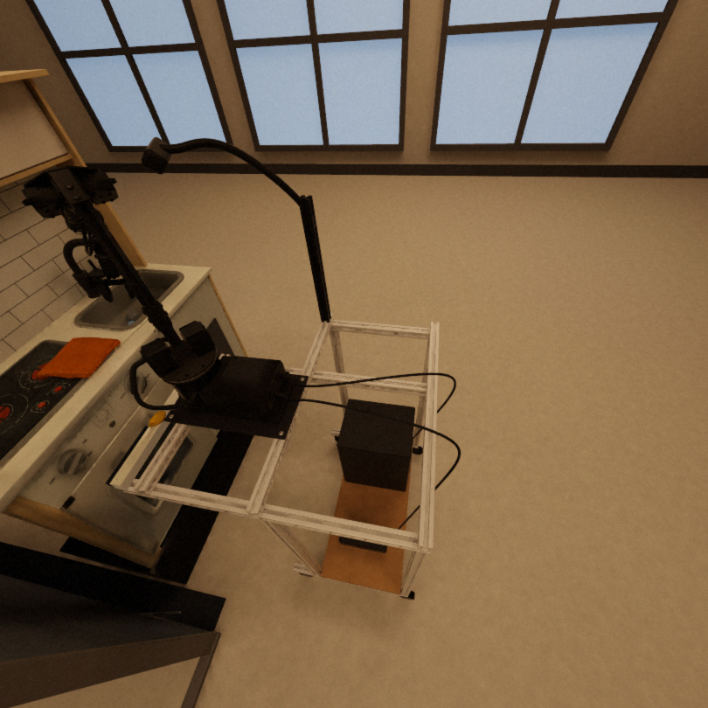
[request] What distance separates the orange folded cloth located at column 84, row 355 from the camera? Answer in inches.
[reply] 26.2
[request] What's the distance to pixel column 475, row 496 from the camera position? Answer in inches.
[reply] 42.2
[request] i need the depth for pixel column 515, row 360
Answer in inches.
[reply] 57.4
[request] which is deeper pixel column 460, row 376 or pixel column 196, row 620
[reply] pixel column 460, row 376
